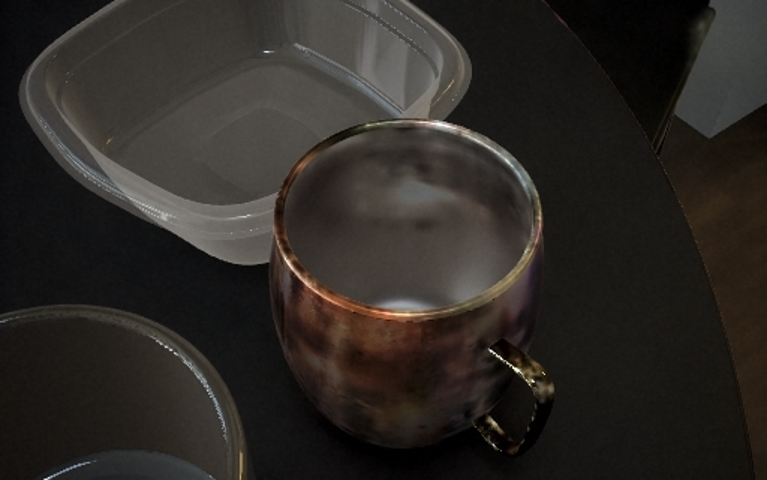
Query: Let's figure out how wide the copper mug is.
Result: ~8.9 cm
